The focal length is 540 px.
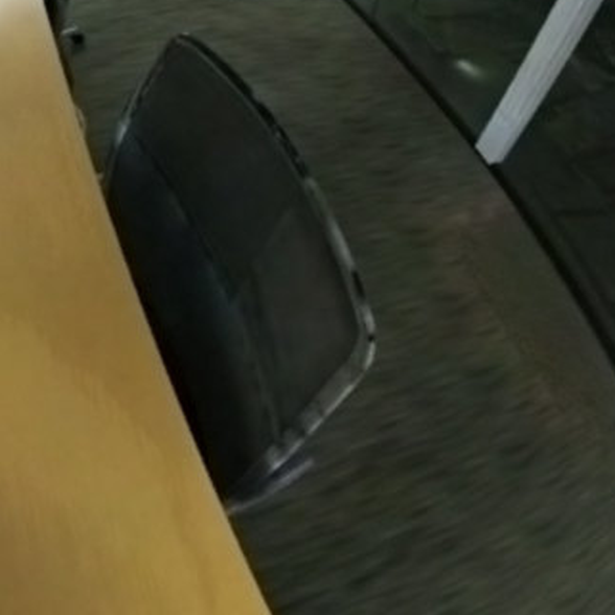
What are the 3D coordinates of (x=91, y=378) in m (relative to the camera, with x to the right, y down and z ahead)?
(-0.227, 0.077, 0.534)

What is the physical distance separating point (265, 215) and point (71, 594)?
445 mm

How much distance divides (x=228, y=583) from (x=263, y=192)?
0.41m

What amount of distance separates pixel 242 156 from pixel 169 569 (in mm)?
448

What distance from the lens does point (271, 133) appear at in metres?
0.55

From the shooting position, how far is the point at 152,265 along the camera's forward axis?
0.84 metres

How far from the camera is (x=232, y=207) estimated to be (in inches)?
24.47

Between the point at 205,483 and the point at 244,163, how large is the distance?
34.9 cm

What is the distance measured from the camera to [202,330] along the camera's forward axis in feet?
2.45

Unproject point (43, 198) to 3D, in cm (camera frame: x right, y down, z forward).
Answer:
(-33.3, -13.7, 61.6)

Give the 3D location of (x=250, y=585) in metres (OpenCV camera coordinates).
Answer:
(-0.050, 0.271, 0.477)

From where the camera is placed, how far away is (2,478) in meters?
0.47

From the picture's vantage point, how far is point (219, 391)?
2.382 ft

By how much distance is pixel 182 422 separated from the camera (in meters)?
0.54

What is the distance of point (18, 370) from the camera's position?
0.52 meters

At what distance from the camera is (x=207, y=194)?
653 mm
